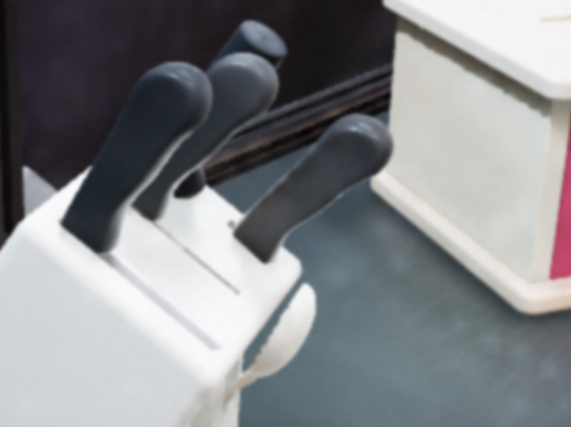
1. What depth does the camera see the knife block at 80,412 at in inches? Tell me briefly.
13.6 inches from the camera.
2. Camera-to-toy paring knife at 365,148 range in inches? Tell me briefly.
Close to 13.8 inches.
3. quick check: the spot at pixel 34,380 or the spot at pixel 367,407 closer to cam? Tell me briefly.
Looks like the spot at pixel 34,380.
4. Find the real distance, not the image one, between the knife block at 80,412 and the toy paring knife at 365,148. [inches] Tell me briefly.
That's roughly 4.1 inches.
5. depth of the spot at pixel 452,67
[inches] Tell me briefly.
About 24.0 inches from the camera.
6. How far away from the viewer does the spot at pixel 72,280 sit in inches? Tell me briefly.
Looks like 13.0 inches.
7. Is the spot at pixel 233,212 farther from the camera than the spot at pixel 326,257? Write 1 for yes and 0 for no.
0
8. How far from the camera would you say the spot at pixel 184,193 is in inches? Tell me briefly.
Its depth is about 14.7 inches.
